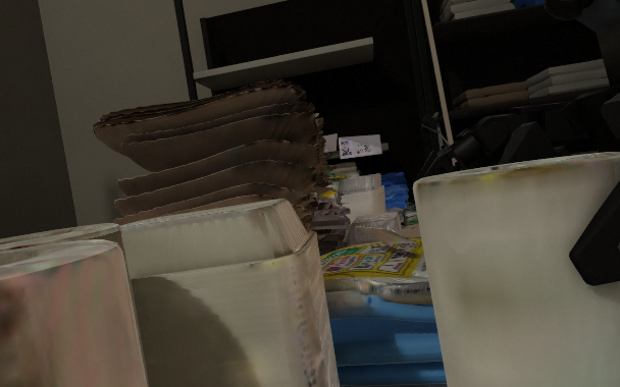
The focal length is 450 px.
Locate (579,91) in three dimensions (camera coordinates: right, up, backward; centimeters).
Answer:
(107.5, 40.8, -179.4)

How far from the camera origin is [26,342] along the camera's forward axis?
10.0 cm

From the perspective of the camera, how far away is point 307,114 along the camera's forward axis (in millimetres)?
625

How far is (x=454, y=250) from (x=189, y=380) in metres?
0.20

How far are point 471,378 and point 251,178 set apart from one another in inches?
17.90

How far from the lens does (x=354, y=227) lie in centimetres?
101.0

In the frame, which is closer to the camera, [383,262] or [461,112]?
[383,262]

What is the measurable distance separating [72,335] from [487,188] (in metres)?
0.15

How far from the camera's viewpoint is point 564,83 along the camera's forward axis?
6.022 feet

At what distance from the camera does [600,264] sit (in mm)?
164

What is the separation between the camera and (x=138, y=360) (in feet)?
0.45

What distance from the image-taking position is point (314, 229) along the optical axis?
102.4cm

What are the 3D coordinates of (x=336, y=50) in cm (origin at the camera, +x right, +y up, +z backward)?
(11.1, 61.3, -193.5)

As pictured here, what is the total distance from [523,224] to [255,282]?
0.18 metres

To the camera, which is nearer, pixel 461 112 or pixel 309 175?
pixel 309 175

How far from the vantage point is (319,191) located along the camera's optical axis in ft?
4.04

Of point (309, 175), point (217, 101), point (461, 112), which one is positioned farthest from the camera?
point (461, 112)

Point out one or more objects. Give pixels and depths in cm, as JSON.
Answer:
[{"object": "blue pack", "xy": [368, 310], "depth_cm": 41.8}]
